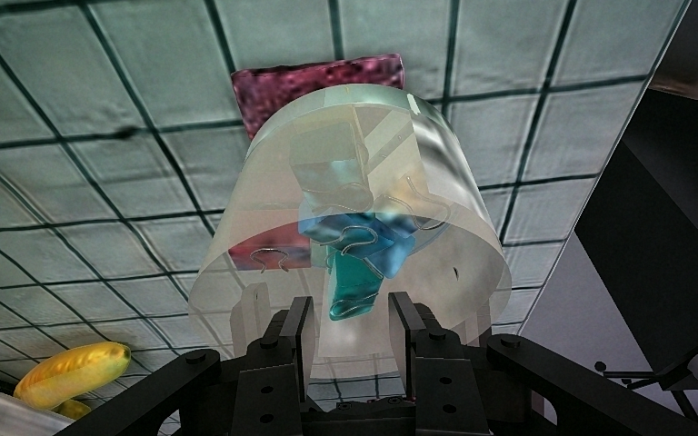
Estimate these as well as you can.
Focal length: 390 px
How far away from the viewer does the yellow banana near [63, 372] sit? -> 270 millimeters
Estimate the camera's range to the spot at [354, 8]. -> 123 millimeters
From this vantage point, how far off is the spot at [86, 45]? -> 129 millimeters
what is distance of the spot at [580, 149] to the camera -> 169 millimeters
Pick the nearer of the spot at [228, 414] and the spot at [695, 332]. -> the spot at [228, 414]
